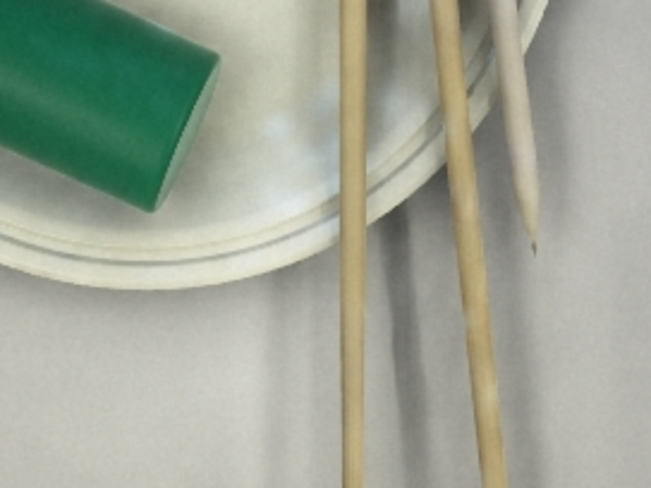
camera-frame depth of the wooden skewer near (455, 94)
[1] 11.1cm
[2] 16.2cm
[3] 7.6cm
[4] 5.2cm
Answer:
[2]
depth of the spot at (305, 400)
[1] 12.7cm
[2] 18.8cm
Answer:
[2]
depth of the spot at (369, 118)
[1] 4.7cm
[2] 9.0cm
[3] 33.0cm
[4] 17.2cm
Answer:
[4]
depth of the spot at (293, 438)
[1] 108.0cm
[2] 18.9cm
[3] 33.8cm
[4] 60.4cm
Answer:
[2]
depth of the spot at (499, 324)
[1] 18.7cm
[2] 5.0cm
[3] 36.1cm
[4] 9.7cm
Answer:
[1]
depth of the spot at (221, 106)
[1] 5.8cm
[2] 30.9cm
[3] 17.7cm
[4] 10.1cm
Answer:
[3]
